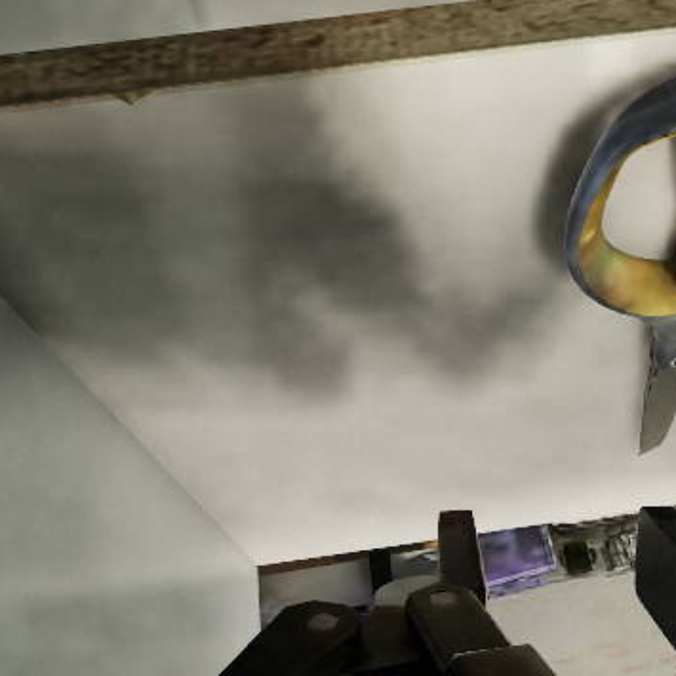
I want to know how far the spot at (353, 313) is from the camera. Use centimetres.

about 19.0 cm

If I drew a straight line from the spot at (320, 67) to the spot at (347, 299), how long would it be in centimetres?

about 6.7 cm

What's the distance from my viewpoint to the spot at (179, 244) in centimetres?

about 16.3 cm

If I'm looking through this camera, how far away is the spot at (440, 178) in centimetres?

about 15.1 cm

